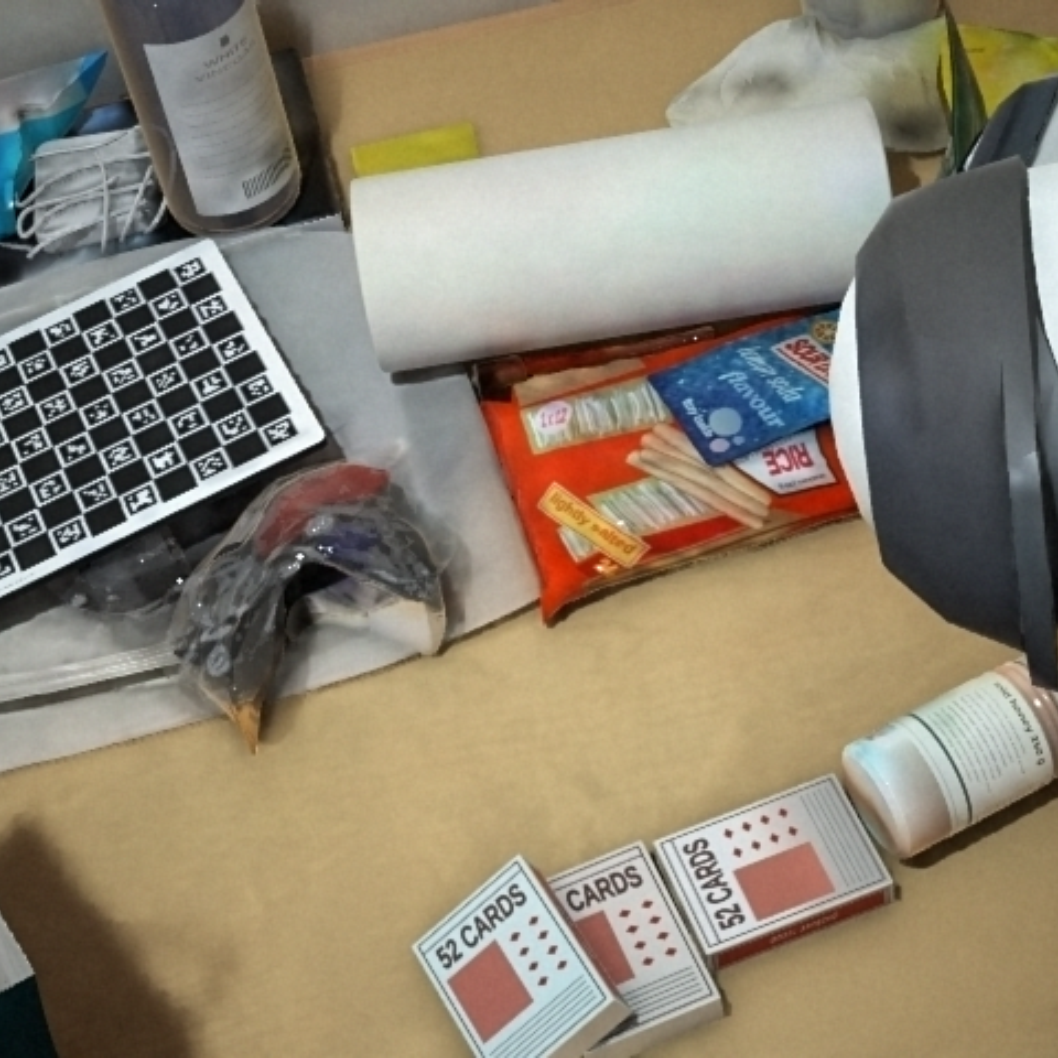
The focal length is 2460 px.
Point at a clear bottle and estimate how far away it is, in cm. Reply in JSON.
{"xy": [214, 137], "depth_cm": 136.3}
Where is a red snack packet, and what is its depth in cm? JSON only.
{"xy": [664, 508], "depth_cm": 123.3}
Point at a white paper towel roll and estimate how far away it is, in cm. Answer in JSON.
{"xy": [655, 201], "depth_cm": 127.8}
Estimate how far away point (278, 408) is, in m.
1.296
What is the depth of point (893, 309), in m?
0.517
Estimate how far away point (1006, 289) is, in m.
0.503
